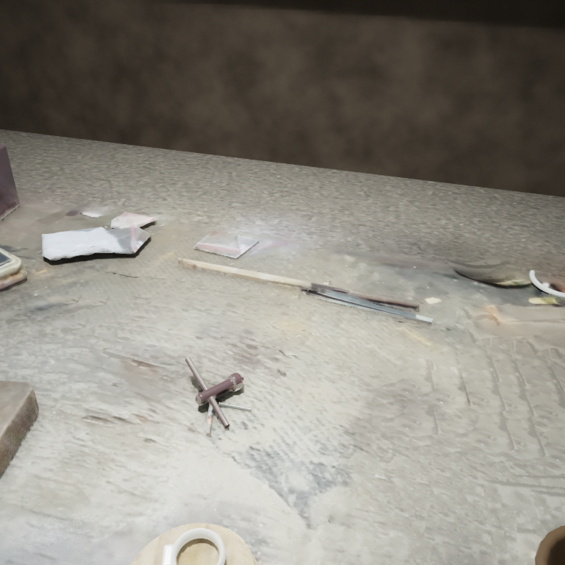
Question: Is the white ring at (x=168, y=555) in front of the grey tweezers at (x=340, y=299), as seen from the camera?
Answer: Yes.

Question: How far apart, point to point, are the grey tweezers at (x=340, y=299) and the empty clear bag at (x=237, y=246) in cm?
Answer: 12.6 cm.

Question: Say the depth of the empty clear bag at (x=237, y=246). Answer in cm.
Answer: 48.4 cm.

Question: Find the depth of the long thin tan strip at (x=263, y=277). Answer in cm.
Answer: 43.6 cm.

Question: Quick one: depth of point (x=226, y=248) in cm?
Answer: 48.2 cm.

